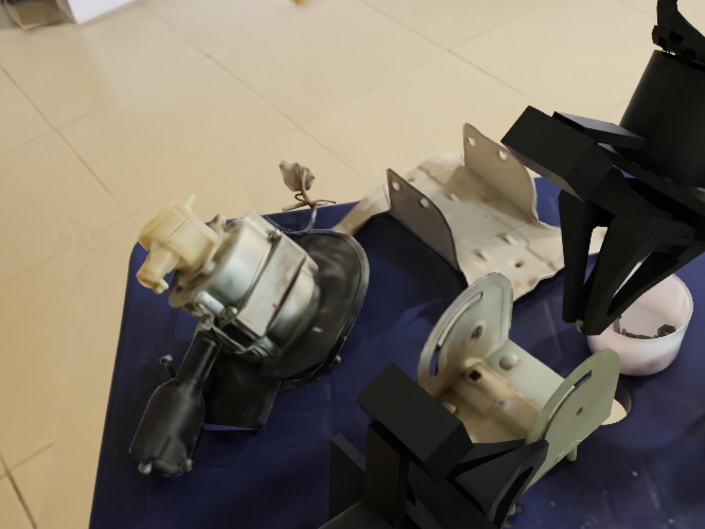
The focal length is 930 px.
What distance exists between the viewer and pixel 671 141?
0.466 m

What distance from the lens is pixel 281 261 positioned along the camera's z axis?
59.2 centimetres

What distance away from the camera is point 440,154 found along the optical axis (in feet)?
2.530

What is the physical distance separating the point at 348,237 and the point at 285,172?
149 mm

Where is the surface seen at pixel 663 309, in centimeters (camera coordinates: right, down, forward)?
(20.8, 2.9, 63.8)

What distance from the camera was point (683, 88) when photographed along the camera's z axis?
0.458 metres

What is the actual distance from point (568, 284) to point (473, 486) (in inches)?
5.44

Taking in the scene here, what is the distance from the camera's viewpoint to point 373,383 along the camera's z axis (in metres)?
0.395

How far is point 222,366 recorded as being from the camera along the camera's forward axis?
0.610 meters

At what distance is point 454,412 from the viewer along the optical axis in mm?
549

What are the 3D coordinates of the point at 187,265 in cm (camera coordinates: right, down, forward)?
(-10.2, 0.1, 57.1)

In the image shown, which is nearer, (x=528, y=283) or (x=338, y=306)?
(x=338, y=306)

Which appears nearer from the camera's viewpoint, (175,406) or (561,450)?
(561,450)

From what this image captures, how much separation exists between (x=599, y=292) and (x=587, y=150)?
0.113m

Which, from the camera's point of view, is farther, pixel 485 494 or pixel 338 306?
pixel 338 306

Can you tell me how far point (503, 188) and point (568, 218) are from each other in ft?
0.710

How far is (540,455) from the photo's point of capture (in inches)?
19.17

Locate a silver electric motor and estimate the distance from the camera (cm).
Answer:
(279, 311), 58.4 cm
